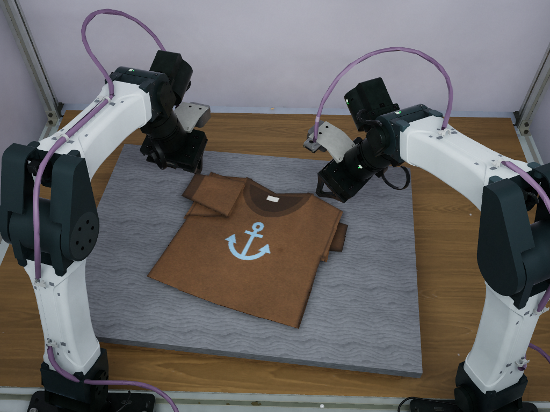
Measured from the camera, the brown shirt at [250, 269] is 0.93 metres away.
The z-distance from the camera to the surface at [485, 17] is 1.16 metres.
From the camera's viewpoint, the closer of the surface at [260, 54] and the surface at [145, 214] is the surface at [145, 214].
The brown shirt at [250, 269] and the surface at [476, 308] sit about 0.42 metres from each other.
